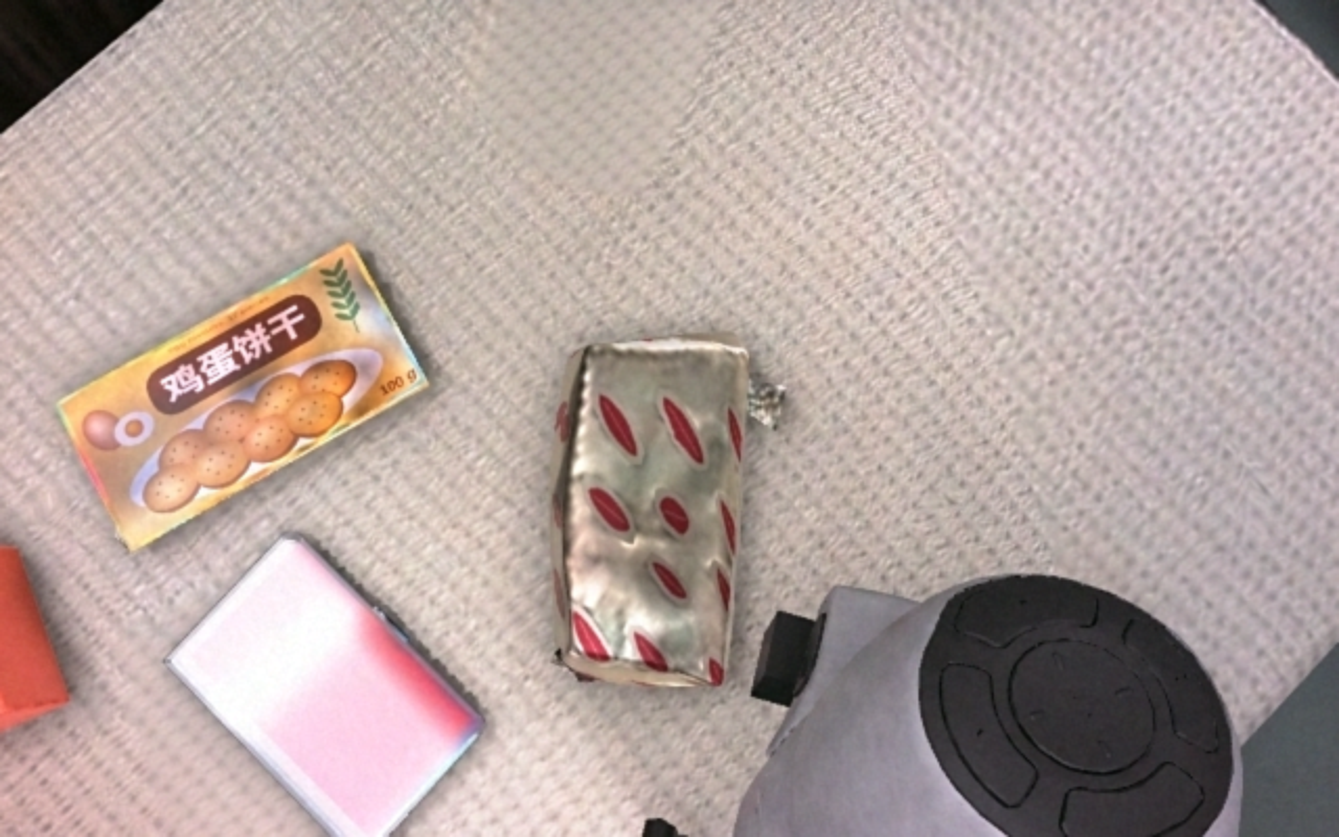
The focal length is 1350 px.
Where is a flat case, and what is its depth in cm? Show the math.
Location: (352, 775)
Endpoints: (226, 594), (426, 794)
Size in the image = √((426 − 226)² + (794 − 594)²) = 283 px
True size ≈ 12.5 cm
Depth = focal length × true size / size in the image = 1350 × 12.5 / 283 = 59.6 cm
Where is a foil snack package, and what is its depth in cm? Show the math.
Location: (620, 459)
Endpoints: (624, 684), (682, 335)
Size in the image = √((682 − 624)² + (684 − 335)²) = 354 px
True size ≈ 15.6 cm
Depth = focal length × true size / size in the image = 1350 × 15.6 / 354 = 59.5 cm
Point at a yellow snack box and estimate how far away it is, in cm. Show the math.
Location: (208, 383)
Endpoints: (92, 477), (390, 315)
Size in the image = √((390 − 92)² + (477 − 315)²) = 339 px
True size ≈ 14.9 cm
Depth = focal length × true size / size in the image = 1350 × 14.9 / 339 = 59.3 cm
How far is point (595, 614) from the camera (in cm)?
57.9
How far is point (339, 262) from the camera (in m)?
0.62
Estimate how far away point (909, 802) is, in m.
0.29
